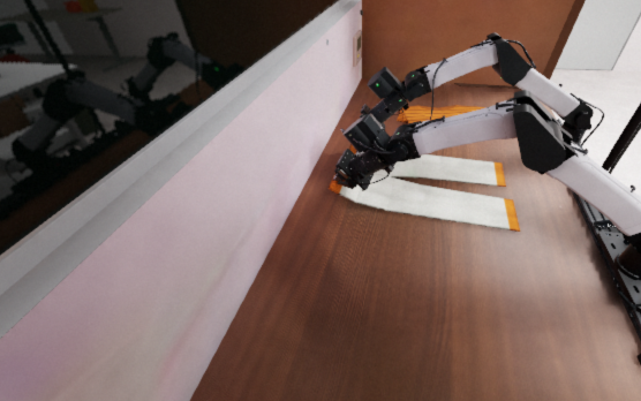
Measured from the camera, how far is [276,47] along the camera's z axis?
766 millimetres

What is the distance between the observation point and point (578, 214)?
2.631 feet

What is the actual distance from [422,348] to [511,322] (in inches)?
7.30

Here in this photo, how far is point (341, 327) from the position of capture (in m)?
0.623

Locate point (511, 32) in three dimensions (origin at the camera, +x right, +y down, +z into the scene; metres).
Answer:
(0.779, -0.686, 1.259)

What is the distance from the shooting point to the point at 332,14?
1.130 metres

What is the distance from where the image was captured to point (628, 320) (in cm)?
59.5

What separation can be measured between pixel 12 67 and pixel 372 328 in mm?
630

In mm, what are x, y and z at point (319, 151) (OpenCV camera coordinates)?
(-2, -170, 1076)

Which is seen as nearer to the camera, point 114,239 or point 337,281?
point 114,239

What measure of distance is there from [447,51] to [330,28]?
67.2 centimetres

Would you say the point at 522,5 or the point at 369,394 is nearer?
the point at 369,394

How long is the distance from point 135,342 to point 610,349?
770mm

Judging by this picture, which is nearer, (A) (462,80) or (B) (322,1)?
(B) (322,1)

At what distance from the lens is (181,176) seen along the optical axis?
0.443m

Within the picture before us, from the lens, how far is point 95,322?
0.348 m

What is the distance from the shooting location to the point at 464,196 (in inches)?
34.45
